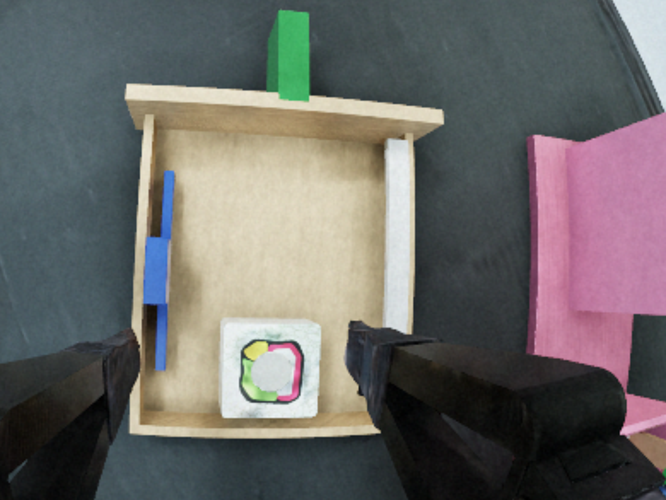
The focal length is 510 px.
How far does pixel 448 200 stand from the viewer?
0.787 ft

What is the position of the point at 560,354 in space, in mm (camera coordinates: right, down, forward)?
(121, 55, 247)

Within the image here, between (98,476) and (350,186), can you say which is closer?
(98,476)

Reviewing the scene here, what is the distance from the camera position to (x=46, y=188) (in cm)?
18.9

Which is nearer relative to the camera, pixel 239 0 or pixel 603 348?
pixel 239 0

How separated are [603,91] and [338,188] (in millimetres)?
190

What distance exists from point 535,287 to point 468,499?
0.560 ft

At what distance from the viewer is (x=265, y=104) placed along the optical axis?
0.574 ft

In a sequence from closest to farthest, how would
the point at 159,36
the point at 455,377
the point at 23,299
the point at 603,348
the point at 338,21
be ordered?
the point at 455,377
the point at 23,299
the point at 159,36
the point at 338,21
the point at 603,348

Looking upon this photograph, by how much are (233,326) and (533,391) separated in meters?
0.13

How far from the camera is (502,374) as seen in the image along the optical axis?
0.266 ft

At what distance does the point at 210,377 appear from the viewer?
203 millimetres

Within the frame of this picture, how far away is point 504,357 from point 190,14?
0.652ft

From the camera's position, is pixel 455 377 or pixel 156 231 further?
pixel 156 231

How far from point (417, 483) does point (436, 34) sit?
217mm

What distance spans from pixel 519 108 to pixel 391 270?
12.5cm

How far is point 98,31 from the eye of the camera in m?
0.20

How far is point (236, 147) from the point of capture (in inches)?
8.23

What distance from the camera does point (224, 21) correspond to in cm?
21.3

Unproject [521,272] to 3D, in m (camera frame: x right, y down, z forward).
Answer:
(0.098, 0.013, 0.251)

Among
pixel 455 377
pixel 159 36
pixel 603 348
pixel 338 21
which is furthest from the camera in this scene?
pixel 603 348

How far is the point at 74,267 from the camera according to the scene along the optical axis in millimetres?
191

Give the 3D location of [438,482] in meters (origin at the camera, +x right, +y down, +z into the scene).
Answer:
(0.024, 0.048, 0.098)
